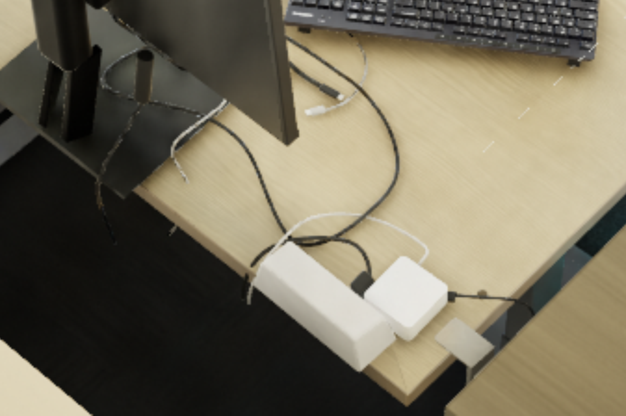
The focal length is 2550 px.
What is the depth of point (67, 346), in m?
4.145
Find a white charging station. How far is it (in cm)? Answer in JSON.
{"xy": [320, 312], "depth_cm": 324.4}
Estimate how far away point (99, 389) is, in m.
4.097
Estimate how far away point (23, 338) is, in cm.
415.4
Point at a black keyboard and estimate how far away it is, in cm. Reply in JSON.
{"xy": [524, 19], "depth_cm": 356.3}
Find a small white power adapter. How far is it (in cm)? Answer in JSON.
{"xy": [411, 309], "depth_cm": 327.7}
